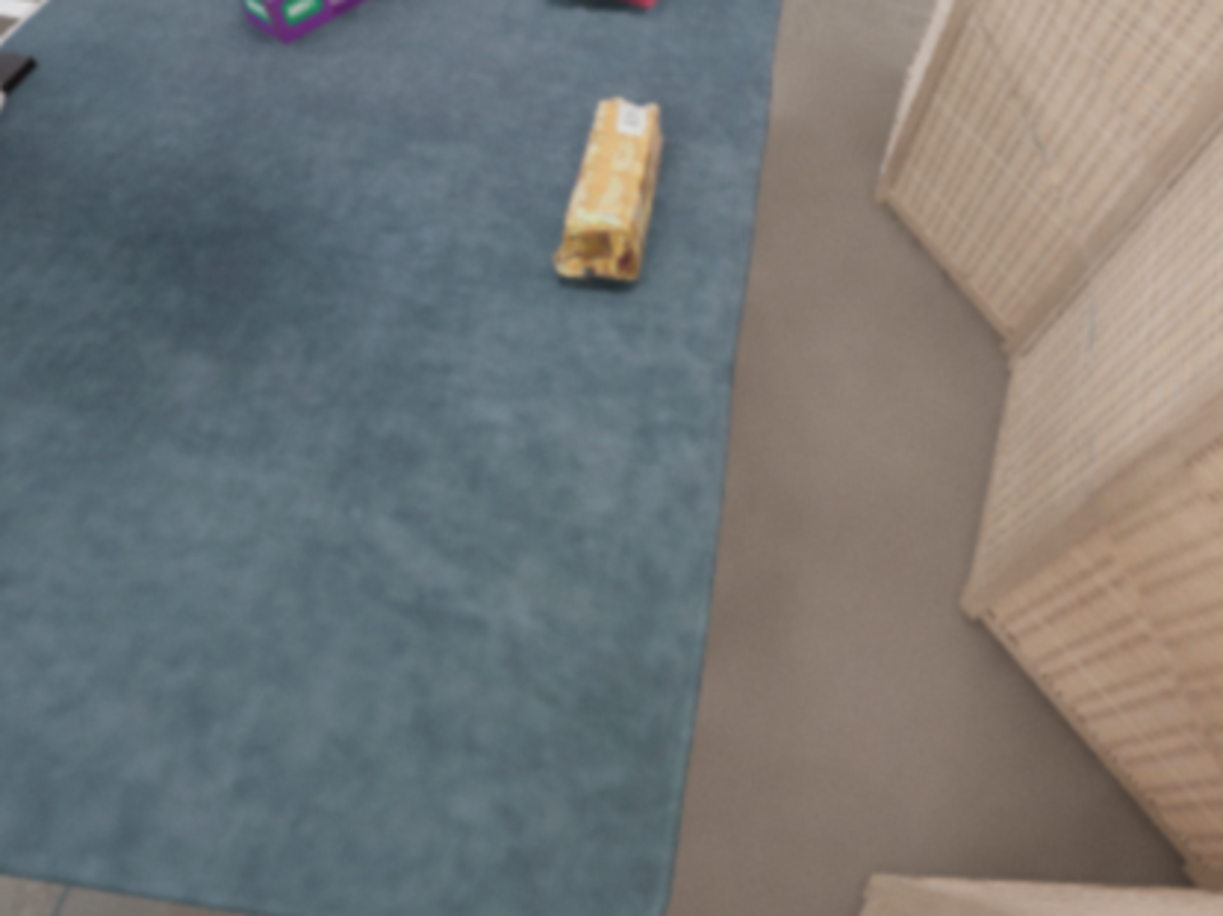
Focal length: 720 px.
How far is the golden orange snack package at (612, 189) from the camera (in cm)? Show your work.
Actual size ≈ 5.9 cm
Edges: (578, 182), (650, 198)
Size in pixels = √((650 − 578)² + (198 − 182)²) = 74 px
Depth = focal length × actual size / size in pixels = 720 × 5.9 / 74 = 57.4 cm
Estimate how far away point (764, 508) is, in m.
1.293
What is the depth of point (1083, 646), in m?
1.027
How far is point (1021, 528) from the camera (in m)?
1.097
